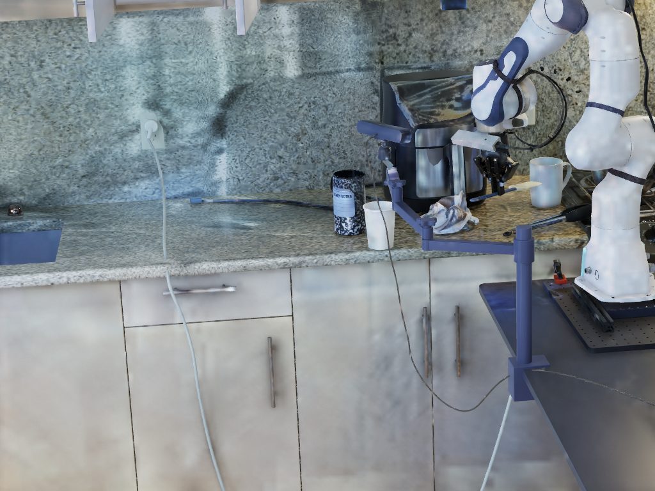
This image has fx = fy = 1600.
Operator: From this vantage point, how far off is the black speckled mug at (353, 216), in feet?
Robot: ~13.7 feet
Operator: The white panel at (251, 6): more than 6.8 feet from the lens or not?
Robot: yes
Operator: Depth of the crumpled patterned cloth at (459, 214) from the viewer, in feet?
Robot: ~13.7 feet
Operator: What's nearer the camera in this picture, the white mug at (553, 182) or the surface at (635, 312)?
Robot: the surface at (635, 312)
Operator: Find the real distance, not the image one, between the white panel at (251, 6) and the surface at (226, 384). In feet, please.
Robot: ~3.2 feet
Operator: I need the actual distance from the black speckled mug at (353, 216) to the crumpled patterned cloth at (459, 214), not the on-screen one. In feet, please.
Robot: ~0.9 feet
